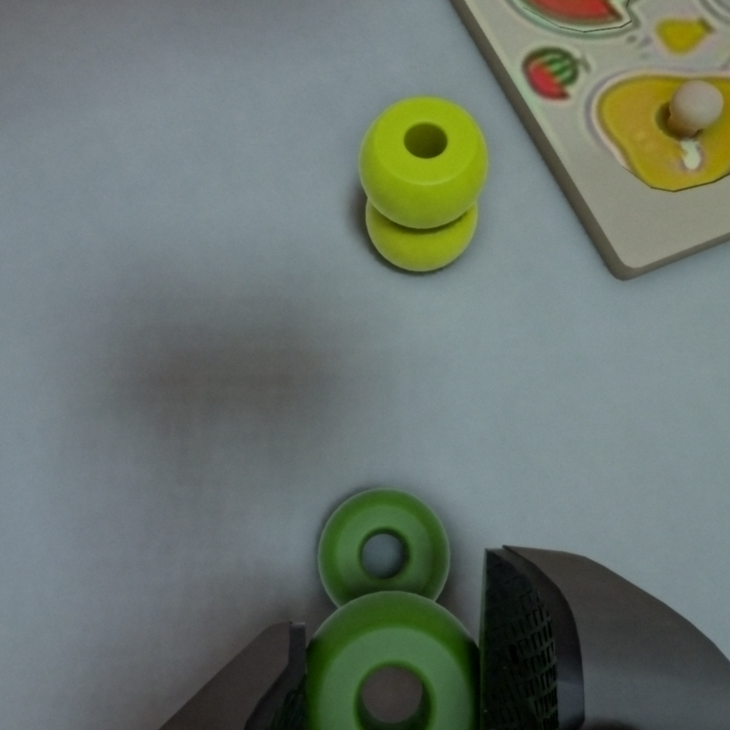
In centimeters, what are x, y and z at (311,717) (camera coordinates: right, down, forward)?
(-0.8, 5.1, 9.3)

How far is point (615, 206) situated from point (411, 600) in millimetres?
128

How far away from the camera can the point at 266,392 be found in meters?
0.170

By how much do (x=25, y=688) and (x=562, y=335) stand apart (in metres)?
0.157

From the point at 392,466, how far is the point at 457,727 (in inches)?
3.00

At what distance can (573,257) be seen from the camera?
18.1 centimetres

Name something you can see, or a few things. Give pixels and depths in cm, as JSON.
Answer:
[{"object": "green bead", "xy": [345, 533], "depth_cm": 14.0}, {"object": "yellow-green bead", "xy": [421, 141], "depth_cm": 15.8}, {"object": "wooden fruit puzzle board", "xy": [608, 208], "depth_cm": 17.7}]

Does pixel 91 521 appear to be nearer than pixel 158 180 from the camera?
Yes

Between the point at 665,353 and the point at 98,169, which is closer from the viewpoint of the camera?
the point at 665,353

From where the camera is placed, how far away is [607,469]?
0.162m

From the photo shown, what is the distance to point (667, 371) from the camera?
0.170m

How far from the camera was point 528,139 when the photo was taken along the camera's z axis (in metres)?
0.194

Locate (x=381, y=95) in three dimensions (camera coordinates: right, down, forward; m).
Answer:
(0.005, -0.085, 0.200)

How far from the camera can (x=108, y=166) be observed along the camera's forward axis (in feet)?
0.634

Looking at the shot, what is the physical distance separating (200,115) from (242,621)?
0.147 metres

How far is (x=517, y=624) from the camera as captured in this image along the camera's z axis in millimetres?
79

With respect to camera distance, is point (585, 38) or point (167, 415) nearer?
point (167, 415)

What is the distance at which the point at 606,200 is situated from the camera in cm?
17.8
